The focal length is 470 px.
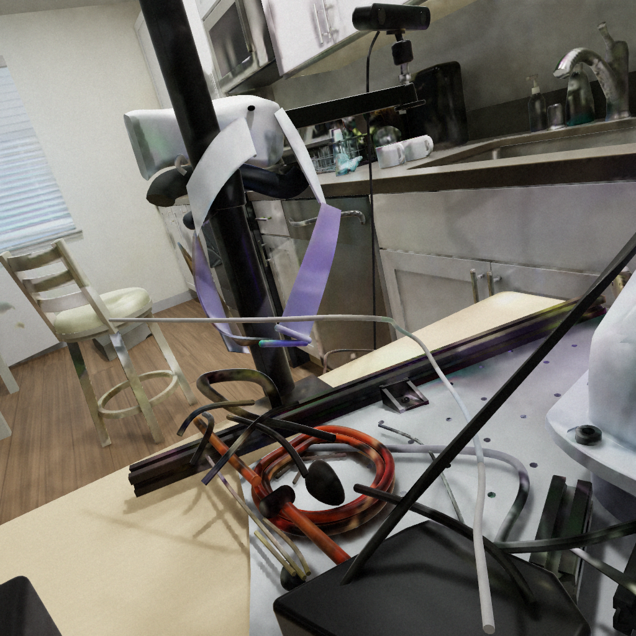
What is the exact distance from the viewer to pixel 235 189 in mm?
431

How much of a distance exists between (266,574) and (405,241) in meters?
1.142

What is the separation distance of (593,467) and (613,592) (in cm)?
5.8

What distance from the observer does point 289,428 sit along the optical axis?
36.5 cm

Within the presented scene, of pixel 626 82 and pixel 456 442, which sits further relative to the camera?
pixel 626 82

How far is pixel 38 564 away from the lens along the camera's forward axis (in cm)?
35.4

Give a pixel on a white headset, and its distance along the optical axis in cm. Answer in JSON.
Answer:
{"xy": [245, 140], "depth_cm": 39.2}

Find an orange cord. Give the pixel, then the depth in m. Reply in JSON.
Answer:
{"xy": [326, 520], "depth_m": 0.294}

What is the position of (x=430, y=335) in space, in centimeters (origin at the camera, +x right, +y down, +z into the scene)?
(13.5, 2.1, 56.7)

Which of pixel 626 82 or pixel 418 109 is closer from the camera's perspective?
pixel 626 82

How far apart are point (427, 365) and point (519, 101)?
1449 millimetres

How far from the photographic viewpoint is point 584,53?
1.103 metres

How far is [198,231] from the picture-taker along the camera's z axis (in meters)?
0.374

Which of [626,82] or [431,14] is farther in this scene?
[431,14]

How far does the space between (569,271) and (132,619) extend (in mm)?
919

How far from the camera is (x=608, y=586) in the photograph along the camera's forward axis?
0.228 meters

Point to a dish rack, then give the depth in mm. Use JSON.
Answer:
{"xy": [351, 138], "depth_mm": 1885}

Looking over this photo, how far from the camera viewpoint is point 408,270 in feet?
4.466

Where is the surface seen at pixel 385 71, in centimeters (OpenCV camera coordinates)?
(29.2, -106.6, 203.7)

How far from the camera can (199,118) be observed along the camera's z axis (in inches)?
16.08
